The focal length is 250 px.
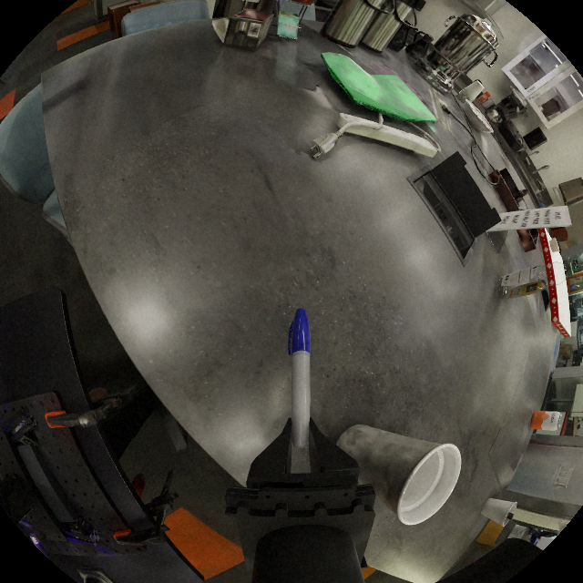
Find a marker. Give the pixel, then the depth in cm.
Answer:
(300,392), 19.6 cm

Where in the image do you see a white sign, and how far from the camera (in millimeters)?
(515, 221), 482 millimeters

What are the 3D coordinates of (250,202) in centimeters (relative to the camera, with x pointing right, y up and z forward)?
(-5.4, 11.9, 31.6)

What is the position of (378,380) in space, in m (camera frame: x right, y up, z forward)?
(0.124, -0.126, 0.325)

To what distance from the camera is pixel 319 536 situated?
0.265 ft

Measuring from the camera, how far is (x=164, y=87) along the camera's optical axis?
31.0cm

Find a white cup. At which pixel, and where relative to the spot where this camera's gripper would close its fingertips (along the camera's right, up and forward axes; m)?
(424,475), offset (0.142, -0.096, 0.007)

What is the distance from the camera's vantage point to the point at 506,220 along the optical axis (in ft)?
1.706

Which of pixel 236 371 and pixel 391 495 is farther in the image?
pixel 236 371

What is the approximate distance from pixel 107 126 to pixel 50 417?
45.3 cm

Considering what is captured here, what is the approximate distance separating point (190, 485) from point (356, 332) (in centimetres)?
131.0

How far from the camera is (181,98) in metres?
0.316

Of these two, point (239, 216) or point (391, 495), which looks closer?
point (391, 495)

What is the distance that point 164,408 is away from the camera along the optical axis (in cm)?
94.5

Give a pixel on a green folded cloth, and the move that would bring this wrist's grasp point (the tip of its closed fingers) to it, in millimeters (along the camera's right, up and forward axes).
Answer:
(361, 90), offset (146, 557, 218)

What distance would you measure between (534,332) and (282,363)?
0.913 m

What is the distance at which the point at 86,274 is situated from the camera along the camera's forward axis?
22.9 cm

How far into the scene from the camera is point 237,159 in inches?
12.74

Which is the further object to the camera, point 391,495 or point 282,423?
point 282,423

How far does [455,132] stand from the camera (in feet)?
2.102

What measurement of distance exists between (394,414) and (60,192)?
594 mm
